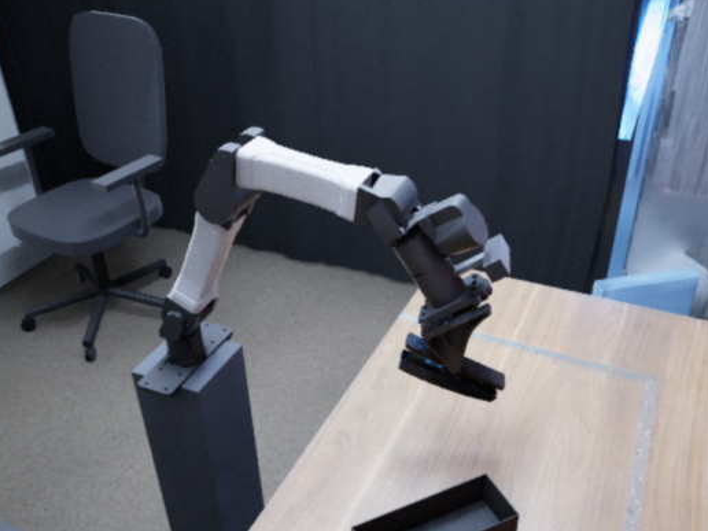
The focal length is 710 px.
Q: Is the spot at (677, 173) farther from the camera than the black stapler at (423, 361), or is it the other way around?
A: the spot at (677, 173)
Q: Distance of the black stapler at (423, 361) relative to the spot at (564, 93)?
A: roughly 1.64 meters
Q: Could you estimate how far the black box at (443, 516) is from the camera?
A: roughly 0.96 meters
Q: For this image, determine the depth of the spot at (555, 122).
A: roughly 2.44 meters
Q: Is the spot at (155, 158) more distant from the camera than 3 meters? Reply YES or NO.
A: NO
